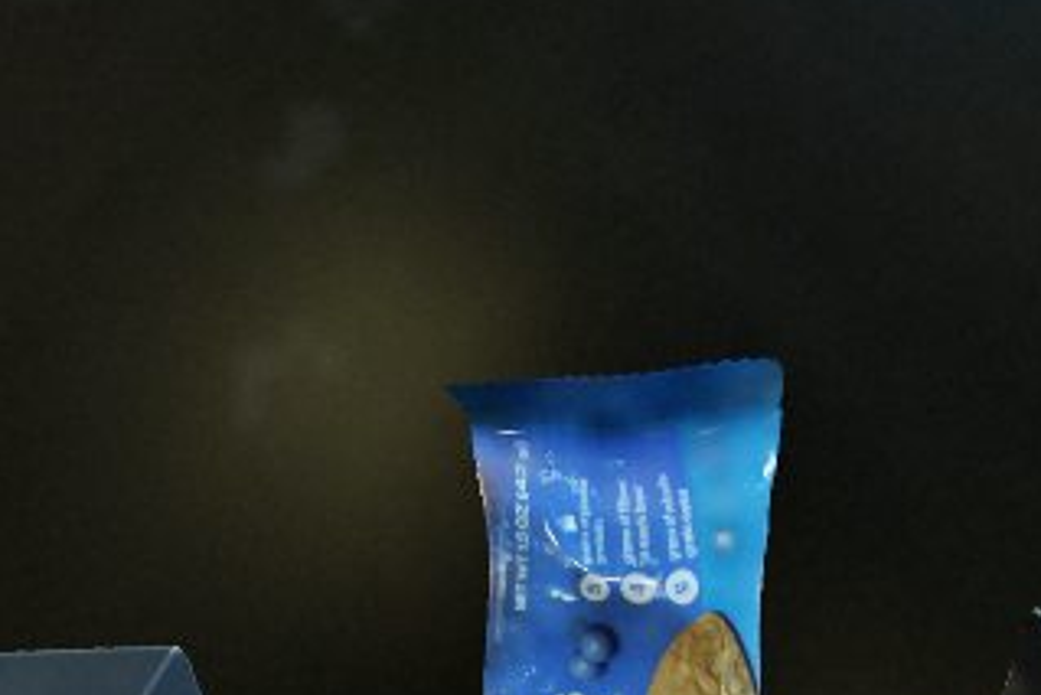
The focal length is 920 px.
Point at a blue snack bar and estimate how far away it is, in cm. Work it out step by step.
Location: (637, 536)
Edges: (490, 597), (760, 574)
Apparent span = √((760 − 490)² + (597 − 574)²) = 271 px
Actual span ≈ 4.0 cm
Depth = focal length × actual span ÷ apparent span = 920 × 4.0 ÷ 271 = 13.6 cm
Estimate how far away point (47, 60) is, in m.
0.176
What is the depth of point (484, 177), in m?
0.180
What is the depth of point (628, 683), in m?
0.136
